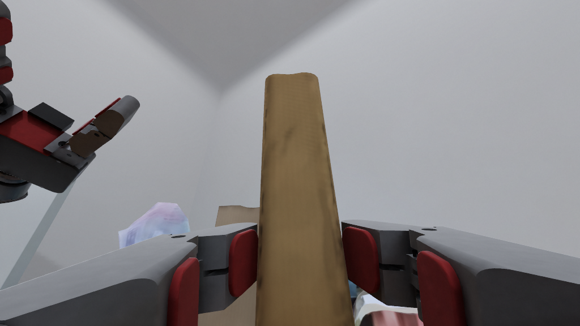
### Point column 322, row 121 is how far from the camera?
Depth: 165 mm.

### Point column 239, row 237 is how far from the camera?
Depth: 110 mm.

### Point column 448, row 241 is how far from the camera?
Depth: 70 mm.

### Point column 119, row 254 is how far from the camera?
Depth: 66 mm.

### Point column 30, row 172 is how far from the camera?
Depth: 329 mm.

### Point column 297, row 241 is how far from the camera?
Depth: 121 mm.

